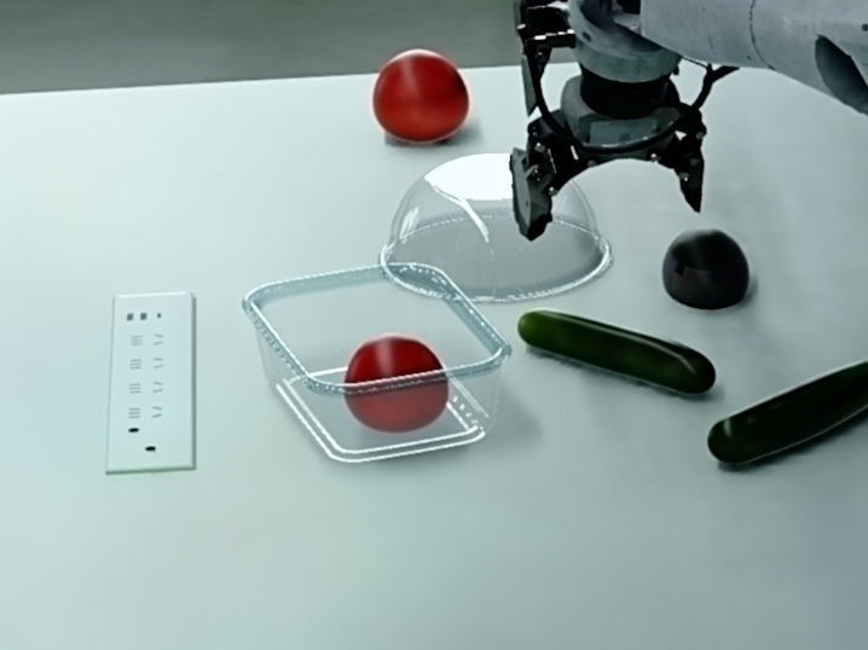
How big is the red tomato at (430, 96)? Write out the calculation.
True size ~ 7.5 cm
Opposite edges: (372, 96), (469, 96)
Size in the image = 469 - 372 = 97 px
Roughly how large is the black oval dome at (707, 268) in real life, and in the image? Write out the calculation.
True size ~ 6.3 cm
Opposite edges: (661, 268), (749, 268)
Size in the image = 749 - 661 = 88 px
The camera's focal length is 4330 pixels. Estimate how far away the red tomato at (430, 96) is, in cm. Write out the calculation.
Distance = focal length * true size / size in the image = 4330 * 7.5 / 97 = 334.8 cm
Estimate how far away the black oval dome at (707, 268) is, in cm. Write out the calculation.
Distance = focal length * true size / size in the image = 4330 * 6.3 / 88 = 310.0 cm
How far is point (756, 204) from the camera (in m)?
3.227
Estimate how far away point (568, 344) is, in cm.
296.4
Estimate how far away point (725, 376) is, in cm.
294.5
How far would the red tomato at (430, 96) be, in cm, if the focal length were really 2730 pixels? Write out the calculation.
Distance = focal length * true size / size in the image = 2730 * 7.5 / 97 = 211.1 cm
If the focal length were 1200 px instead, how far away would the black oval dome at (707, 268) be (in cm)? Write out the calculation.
Distance = focal length * true size / size in the image = 1200 * 6.3 / 88 = 85.9 cm
